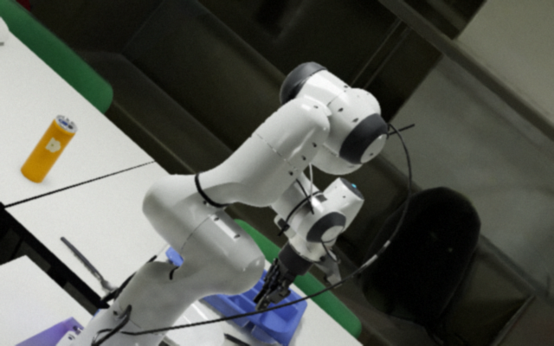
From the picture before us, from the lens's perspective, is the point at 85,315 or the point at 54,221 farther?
the point at 54,221

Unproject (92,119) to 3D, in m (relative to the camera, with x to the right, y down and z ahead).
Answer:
(-0.483, -0.139, 3.407)

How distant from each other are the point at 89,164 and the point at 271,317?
57.8cm

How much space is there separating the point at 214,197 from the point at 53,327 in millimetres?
432

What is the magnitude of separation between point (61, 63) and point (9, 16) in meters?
0.199

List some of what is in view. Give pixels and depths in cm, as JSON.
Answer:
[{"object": "orange drink can", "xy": [32, 166], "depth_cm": 289.6}]

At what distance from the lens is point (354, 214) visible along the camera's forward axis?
275.1 cm

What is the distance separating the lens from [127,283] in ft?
8.030

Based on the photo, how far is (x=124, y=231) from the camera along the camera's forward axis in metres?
3.002

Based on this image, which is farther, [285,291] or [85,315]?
[285,291]

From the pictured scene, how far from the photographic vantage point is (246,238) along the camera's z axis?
2.253m

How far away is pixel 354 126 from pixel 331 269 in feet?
1.890

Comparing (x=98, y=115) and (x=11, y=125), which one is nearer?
(x=11, y=125)

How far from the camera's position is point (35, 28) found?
3.664 meters

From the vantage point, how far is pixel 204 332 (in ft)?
9.210

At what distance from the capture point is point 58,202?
291.5 cm

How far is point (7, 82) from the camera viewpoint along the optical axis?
10.711 feet

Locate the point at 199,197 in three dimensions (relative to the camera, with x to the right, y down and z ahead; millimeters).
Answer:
(-134, 43, 2254)
